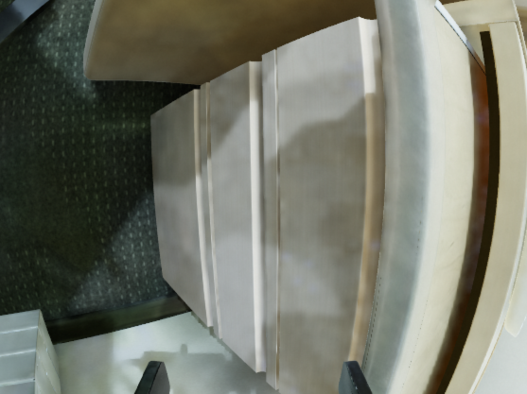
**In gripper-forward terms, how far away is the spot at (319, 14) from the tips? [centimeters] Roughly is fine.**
22 cm forward.

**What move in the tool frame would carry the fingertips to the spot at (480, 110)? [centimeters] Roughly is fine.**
Go 16 cm right, 14 cm up and 4 cm forward.

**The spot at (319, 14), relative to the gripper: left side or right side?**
Right, judging by the image.

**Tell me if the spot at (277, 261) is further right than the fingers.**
Yes

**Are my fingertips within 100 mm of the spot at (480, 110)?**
No

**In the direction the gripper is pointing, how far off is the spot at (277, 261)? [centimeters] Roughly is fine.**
15 cm from the fingertips.

